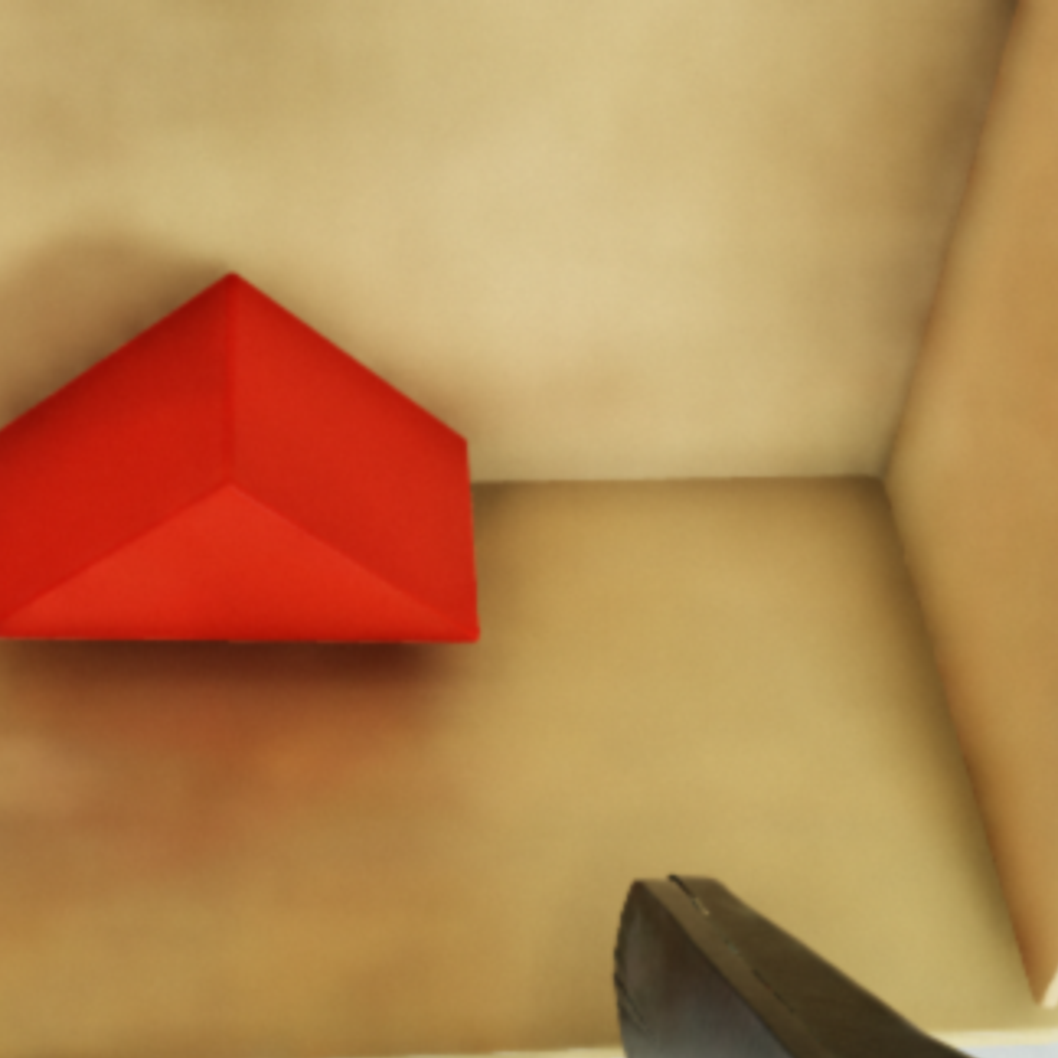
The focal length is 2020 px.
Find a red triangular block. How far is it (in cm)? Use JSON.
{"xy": [236, 406], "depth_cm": 18.0}
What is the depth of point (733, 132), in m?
0.177
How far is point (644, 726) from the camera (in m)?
0.199
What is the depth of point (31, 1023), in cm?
18.1
